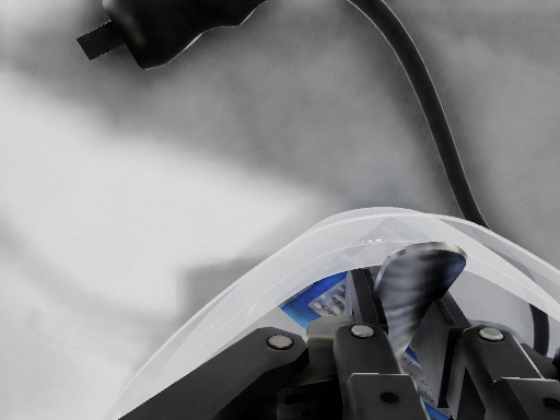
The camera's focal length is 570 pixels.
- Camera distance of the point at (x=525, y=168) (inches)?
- ~6.6 inches
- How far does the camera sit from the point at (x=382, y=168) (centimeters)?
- ~17.0 centimeters
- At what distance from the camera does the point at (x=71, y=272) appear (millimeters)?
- ~193 millimeters
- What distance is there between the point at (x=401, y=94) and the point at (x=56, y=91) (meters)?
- ~0.098 meters
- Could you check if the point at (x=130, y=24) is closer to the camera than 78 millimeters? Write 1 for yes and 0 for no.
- 0
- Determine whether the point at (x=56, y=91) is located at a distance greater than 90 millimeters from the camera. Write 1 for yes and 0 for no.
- 1
